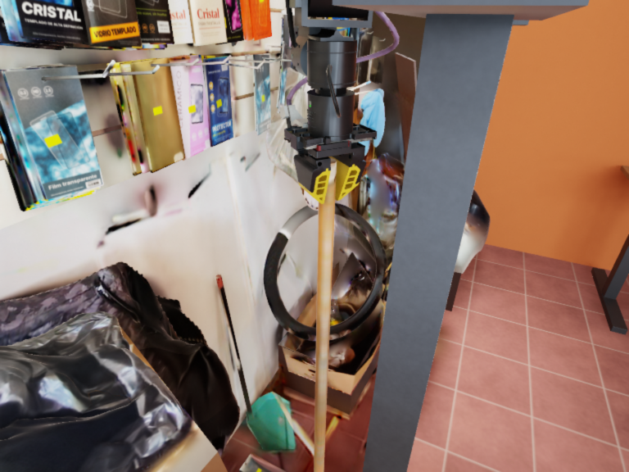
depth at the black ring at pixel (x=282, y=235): 145.8 centimeters
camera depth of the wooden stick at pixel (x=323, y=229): 55.0 centimeters
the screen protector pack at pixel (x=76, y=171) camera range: 57.3 centimeters
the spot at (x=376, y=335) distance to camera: 174.8 centimeters
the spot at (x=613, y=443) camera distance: 152.6 centimeters
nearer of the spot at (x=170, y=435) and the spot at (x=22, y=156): the spot at (x=170, y=435)
